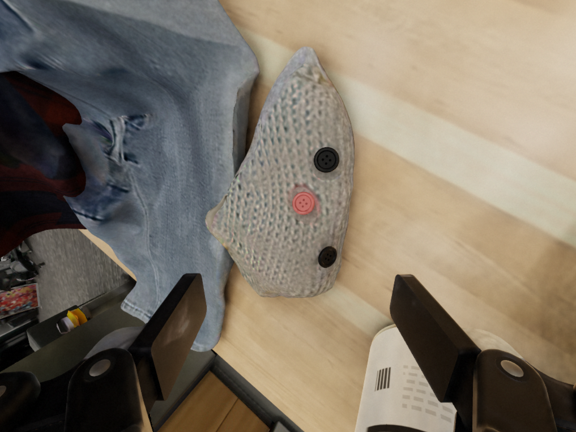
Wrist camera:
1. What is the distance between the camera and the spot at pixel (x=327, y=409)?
~241 millimeters
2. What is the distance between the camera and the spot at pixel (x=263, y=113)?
~146 millimeters
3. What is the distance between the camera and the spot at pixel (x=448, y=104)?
~126 millimeters
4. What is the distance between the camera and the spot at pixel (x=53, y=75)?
~139 millimeters
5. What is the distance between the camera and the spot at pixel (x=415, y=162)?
~141 millimeters
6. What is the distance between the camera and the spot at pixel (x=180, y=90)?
~163 millimeters
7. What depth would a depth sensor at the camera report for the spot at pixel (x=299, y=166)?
~145 millimeters
